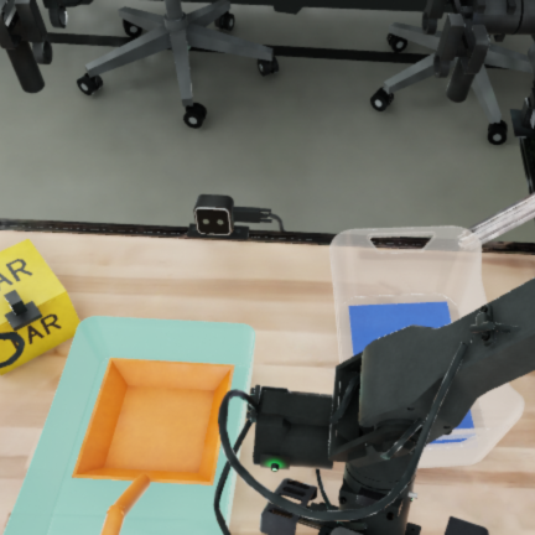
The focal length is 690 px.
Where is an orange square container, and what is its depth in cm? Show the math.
Location: (177, 406)
Endpoints: (85, 434), (217, 458)
Apparent size = √((217 − 85)² + (458 − 434)²) = 134 px
Actual size ≈ 13.4 cm
Distance from the camera = focal length × actual size / apparent size = 690 × 13.4 / 134 = 69.0 cm
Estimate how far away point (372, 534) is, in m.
0.536
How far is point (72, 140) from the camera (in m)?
2.257
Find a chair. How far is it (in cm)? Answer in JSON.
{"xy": [192, 112], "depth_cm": 228.0}
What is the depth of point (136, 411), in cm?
71.8
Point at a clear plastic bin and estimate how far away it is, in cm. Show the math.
Location: (354, 253)
Endpoints: (334, 297), (482, 283)
Apparent size = √((482 − 334)² + (297 − 283)²) = 149 px
Actual size ≈ 17.3 cm
Distance from the camera = focal length × actual size / apparent size = 690 × 17.3 / 149 = 80.1 cm
